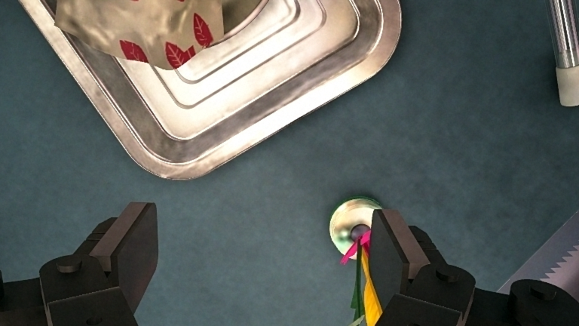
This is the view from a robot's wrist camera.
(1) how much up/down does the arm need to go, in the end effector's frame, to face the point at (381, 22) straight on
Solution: up: 5.9 centimetres
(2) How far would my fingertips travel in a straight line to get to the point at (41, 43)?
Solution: approx. 22.9 centimetres
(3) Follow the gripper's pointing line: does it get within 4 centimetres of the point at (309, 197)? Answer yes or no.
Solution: no
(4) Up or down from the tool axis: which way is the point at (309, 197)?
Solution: down
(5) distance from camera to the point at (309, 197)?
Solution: approx. 33.2 centimetres
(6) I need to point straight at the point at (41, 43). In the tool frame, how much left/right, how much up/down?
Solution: left: 14.0 centimetres, up: 4.6 centimetres
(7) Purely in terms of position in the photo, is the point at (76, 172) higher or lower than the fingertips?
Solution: higher
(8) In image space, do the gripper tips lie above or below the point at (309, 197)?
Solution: below
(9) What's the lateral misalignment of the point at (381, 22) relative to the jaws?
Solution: right: 6.2 centimetres
